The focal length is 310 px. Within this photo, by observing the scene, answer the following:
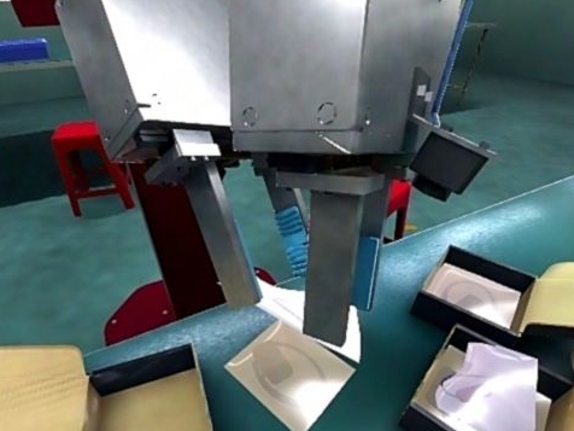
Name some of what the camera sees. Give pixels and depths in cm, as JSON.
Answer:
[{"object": "beige square packet", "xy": [285, 379], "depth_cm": 25.1}]

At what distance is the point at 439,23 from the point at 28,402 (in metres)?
0.33

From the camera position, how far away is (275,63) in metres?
0.10

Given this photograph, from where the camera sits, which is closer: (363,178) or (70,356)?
(363,178)

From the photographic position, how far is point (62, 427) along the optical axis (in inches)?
7.19

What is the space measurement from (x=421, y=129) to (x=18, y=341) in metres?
1.54

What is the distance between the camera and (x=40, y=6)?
13.65 inches

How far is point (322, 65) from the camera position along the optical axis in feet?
0.30

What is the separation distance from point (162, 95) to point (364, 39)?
9.8cm

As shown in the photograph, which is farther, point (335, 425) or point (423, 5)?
point (335, 425)

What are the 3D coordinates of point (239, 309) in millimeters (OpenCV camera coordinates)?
(-56, 110, 334)

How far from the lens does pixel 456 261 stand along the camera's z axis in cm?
39.2

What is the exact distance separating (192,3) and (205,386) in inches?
10.85

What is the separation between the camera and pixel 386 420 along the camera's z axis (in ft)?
0.79

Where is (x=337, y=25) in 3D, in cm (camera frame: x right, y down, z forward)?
(1.1, -4.5, 9.0)

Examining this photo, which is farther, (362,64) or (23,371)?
(23,371)

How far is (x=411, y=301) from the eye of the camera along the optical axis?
1.171 feet

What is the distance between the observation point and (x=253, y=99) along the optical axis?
0.10m
